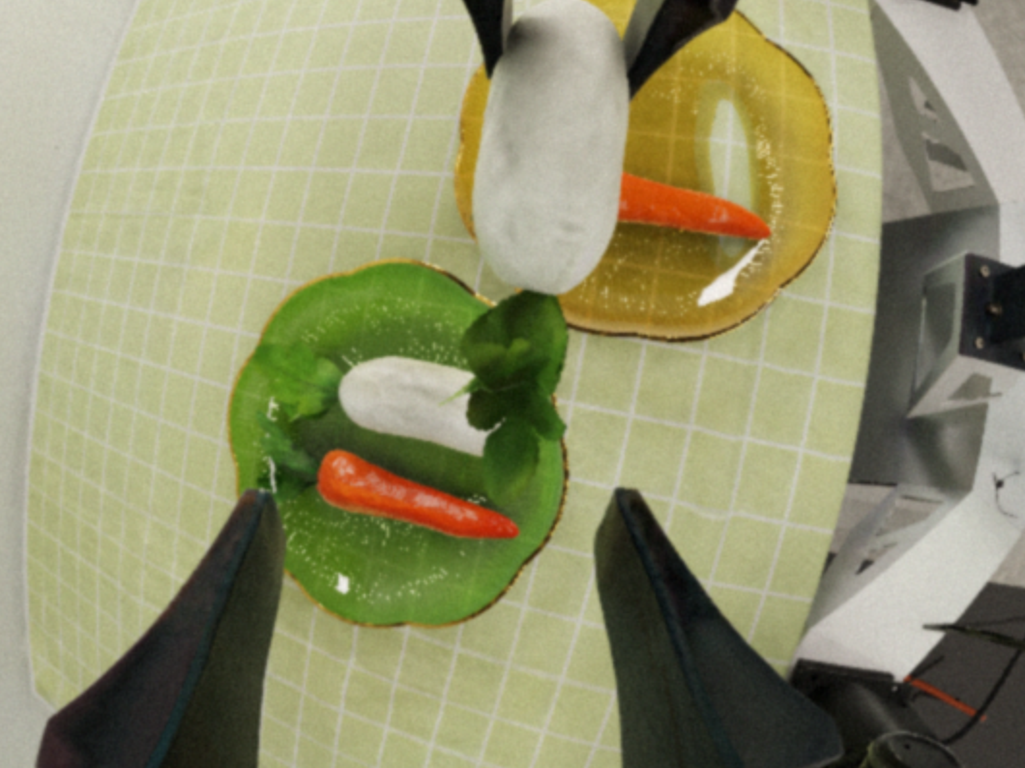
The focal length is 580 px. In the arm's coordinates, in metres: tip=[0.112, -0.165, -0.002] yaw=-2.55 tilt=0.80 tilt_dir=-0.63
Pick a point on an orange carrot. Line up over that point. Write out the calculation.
Orange carrot: pixel (438, 507)
Where the gripper would land: (526, 470)
Gap right in the image ≈ -0.088 m
Gap up in the image ≈ -0.045 m
Image right, in the arm's axes = (cos(yaw), sin(yaw)) = (cos(-2.55), sin(-2.55)) = (-0.830, -0.558)
Image up, in the arm's axes = (-sin(yaw), cos(yaw)) = (0.558, -0.830)
Move = gap right × image right + gap up × image up = -0.088 × (-0.830, -0.558) + (-0.045) × (0.558, -0.830) = (0.048, 0.086) m
Goal = tip + move = (0.112, -0.165) + (0.048, 0.086) = (0.160, -0.079) m
Distance to move = √(0.048² + 0.086²) = 0.098 m
Lined up to begin with (within 0.02 m)? 0.098 ≥ 0.02, so no
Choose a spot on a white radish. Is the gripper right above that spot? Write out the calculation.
White radish: pixel (527, 161)
Where the gripper would land: (526, 470)
Gap right in the image ≈ 0.010 m
Gap up in the image ≈ 0.102 m
Image right, in the arm's axes = (cos(yaw), sin(yaw)) = (cos(-2.55), sin(-2.55)) = (-0.830, -0.558)
Image up, in the arm's axes = (-sin(yaw), cos(yaw)) = (0.558, -0.830)
Move = gap right × image right + gap up × image up = 0.010 × (-0.830, -0.558) + 0.102 × (0.558, -0.830) = (0.049, -0.090) m
Goal = tip + move = (0.112, -0.165) + (0.049, -0.090) = (0.161, -0.255) m
Distance to move = √(0.049² + (-0.090)²) = 0.102 m
Lined up (within 0.02 m)? 0.102 ≥ 0.02, so no
